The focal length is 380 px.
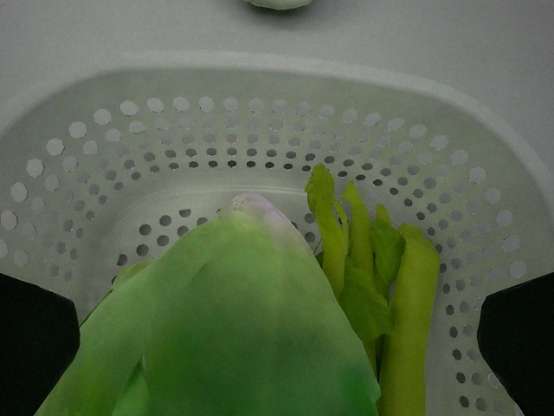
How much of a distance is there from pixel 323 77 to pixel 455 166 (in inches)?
3.25

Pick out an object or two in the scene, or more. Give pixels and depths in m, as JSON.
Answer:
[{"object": "white plastic basket", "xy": [110, 77], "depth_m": 0.157}]

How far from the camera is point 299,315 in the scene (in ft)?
0.463

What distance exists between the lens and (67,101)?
0.508 feet

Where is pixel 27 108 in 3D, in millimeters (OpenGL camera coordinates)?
(-96, 38, -145)

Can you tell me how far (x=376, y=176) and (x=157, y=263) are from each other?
13.6 centimetres

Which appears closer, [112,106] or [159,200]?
[112,106]

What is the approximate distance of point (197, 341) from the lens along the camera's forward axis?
114 mm

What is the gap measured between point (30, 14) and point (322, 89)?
0.747ft

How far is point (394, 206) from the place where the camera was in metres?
0.234

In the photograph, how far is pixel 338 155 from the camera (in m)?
0.214

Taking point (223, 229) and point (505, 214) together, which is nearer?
point (223, 229)

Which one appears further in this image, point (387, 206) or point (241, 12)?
point (241, 12)

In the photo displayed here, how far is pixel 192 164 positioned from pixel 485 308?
0.639 ft

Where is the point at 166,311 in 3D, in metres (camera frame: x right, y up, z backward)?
(-0.036, -0.034, -0.124)

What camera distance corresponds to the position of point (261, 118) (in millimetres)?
191

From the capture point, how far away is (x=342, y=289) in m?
0.190

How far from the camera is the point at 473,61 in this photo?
0.969ft
